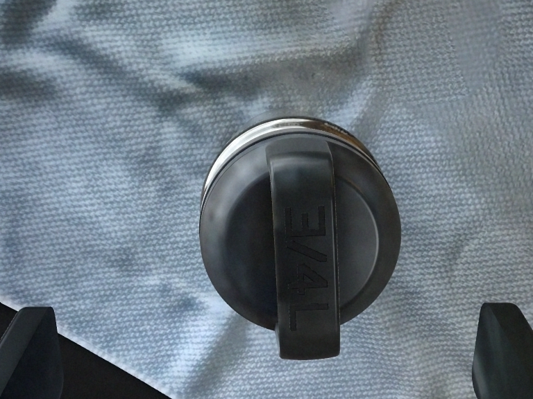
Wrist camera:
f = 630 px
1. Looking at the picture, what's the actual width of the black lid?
0.075 m
